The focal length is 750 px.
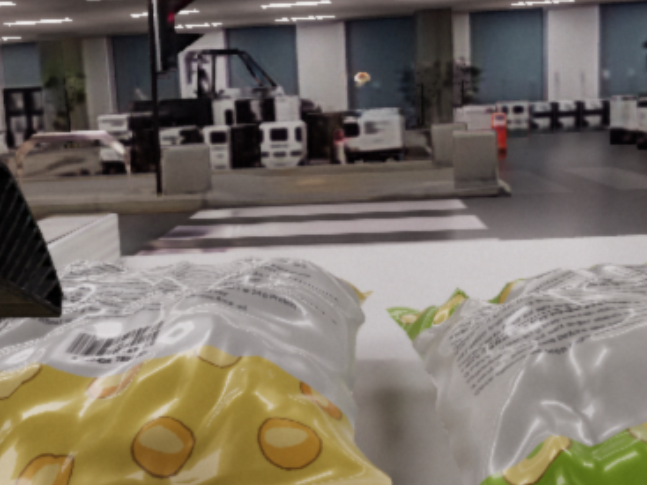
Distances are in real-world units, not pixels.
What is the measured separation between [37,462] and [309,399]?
0.08 m

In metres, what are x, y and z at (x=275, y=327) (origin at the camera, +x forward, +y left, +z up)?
(0.271, 0.017, -0.030)

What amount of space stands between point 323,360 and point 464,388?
5.2 centimetres

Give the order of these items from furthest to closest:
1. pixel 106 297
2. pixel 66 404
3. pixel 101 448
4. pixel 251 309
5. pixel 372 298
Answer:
pixel 372 298 > pixel 106 297 > pixel 251 309 > pixel 66 404 > pixel 101 448

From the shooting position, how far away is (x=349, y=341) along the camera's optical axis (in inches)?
11.62

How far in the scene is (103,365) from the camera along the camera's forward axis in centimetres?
25.1

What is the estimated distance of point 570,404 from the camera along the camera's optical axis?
21.4cm

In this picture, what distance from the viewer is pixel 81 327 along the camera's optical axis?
0.27 m

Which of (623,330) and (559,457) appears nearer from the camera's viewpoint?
(559,457)

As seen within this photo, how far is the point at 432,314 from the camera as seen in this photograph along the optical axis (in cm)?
32.8

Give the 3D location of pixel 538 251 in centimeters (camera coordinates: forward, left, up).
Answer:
(65.4, -18.2, -0.7)

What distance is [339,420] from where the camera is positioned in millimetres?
233

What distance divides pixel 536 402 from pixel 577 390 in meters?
0.01

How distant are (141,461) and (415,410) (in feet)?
0.52

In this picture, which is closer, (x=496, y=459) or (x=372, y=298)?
(x=496, y=459)

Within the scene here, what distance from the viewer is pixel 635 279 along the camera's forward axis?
27.4 cm

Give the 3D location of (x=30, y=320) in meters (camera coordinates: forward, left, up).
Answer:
(0.281, 0.110, -0.029)

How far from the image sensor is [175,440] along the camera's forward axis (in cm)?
21.4

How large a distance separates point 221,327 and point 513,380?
0.10 meters

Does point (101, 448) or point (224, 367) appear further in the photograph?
point (224, 367)

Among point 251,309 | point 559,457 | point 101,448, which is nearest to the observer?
point 559,457

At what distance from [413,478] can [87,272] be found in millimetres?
159

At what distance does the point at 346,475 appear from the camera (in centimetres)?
19.7
